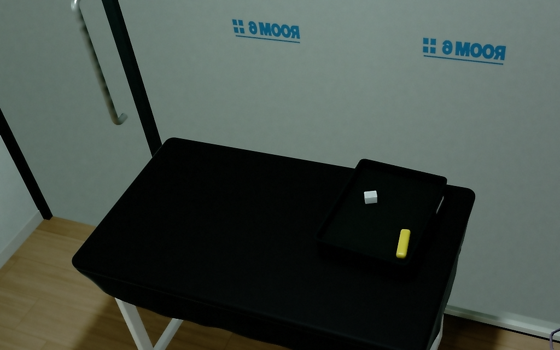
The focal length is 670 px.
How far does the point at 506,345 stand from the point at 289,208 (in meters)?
1.073

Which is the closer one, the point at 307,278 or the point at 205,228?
the point at 307,278

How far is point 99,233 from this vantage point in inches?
91.73

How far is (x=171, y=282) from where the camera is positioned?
2.125 m

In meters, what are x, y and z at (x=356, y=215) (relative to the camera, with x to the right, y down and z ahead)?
(0.247, 0.131, 2.159)

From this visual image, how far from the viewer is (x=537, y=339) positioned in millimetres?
2639

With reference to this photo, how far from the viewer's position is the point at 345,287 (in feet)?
6.650

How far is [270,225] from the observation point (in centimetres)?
226.0

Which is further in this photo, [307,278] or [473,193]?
[473,193]

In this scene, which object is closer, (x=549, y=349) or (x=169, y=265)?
(x=169, y=265)

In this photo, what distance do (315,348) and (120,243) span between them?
76.2 centimetres

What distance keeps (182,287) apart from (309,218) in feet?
1.579

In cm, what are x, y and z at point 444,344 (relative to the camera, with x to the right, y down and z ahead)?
(65.5, 67.7, 267.3)

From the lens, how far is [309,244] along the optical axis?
2.176m

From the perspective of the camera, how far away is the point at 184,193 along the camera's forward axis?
2434 mm

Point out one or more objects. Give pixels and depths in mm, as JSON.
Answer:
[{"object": "yellow bar", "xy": [403, 241], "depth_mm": 2025}, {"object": "black tray", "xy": [374, 239], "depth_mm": 2073}]

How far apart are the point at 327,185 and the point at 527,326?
3.345ft

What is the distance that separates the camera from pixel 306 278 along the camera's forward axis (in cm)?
207.2
